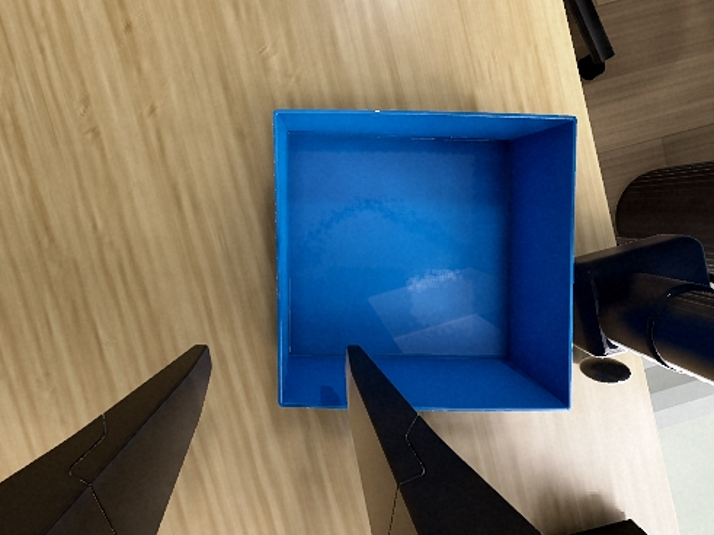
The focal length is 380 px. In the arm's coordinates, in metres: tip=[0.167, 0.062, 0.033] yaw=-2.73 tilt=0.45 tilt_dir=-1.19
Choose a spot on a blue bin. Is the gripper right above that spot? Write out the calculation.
Blue bin: pixel (479, 301)
Where the gripper would land: (289, 303)
Error right in the image ≈ 0.091 m
Error up in the image ≈ 0.001 m
Image right, in the arm's axes = (cos(yaw), sin(yaw)) = (cos(-2.73), sin(-2.73)) = (-0.916, -0.400)
Image up, in the arm's axes = (-sin(yaw), cos(yaw)) = (0.400, -0.916)
Move = error right × image right + error up × image up = 0.091 × (-0.916, -0.400) + 0.001 × (0.400, -0.916) = (-0.083, -0.037) m
Target = tip + move = (0.167, 0.062) + (-0.083, -0.037) = (0.084, 0.025) m
Length of the move = √((-0.083)² + (-0.037)²) = 0.091 m
Lined up (within 0.02 m)? 0.091 ≥ 0.02, so no
